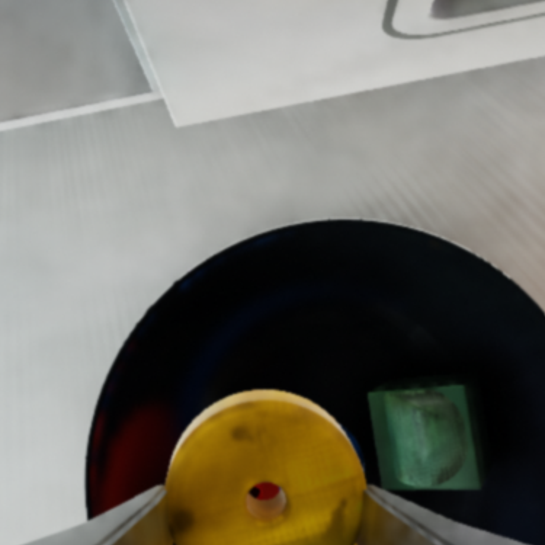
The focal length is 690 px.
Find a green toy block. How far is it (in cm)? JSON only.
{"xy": [429, 452], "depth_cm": 25.6}
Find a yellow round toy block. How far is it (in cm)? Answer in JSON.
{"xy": [259, 438], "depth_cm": 12.2}
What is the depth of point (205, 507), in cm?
12.2
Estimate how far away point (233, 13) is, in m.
0.150
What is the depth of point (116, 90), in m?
0.222
